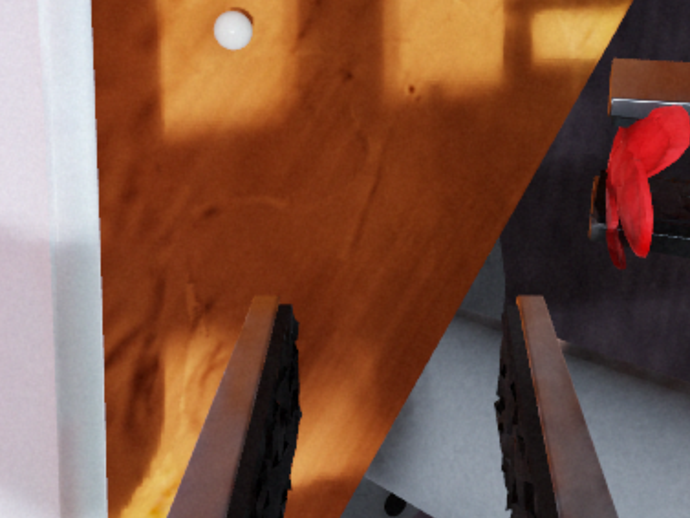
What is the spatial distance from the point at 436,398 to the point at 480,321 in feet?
0.270

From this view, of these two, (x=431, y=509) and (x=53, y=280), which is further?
(x=431, y=509)

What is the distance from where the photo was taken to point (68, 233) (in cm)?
18.4

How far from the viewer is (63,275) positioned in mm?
184

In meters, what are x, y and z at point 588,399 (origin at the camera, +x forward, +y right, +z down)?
(0.570, 0.151, 0.087)

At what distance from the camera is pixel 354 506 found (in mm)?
959

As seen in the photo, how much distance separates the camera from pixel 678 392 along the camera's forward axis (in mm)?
555

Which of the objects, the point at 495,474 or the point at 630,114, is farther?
the point at 495,474

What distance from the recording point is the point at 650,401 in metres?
0.550

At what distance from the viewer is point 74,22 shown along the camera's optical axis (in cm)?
17.7

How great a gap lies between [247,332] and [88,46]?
73 millimetres

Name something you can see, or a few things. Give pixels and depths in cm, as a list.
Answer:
- red petals (665, 129): 16.9 cm

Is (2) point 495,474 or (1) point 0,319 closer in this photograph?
(1) point 0,319

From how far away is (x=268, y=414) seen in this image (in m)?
0.123

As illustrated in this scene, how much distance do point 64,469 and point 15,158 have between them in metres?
0.062

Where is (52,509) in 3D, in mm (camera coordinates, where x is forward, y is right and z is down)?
(197, -60, 52)

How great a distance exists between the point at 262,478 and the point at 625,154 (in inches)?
3.87

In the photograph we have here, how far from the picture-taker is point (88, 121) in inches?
7.17
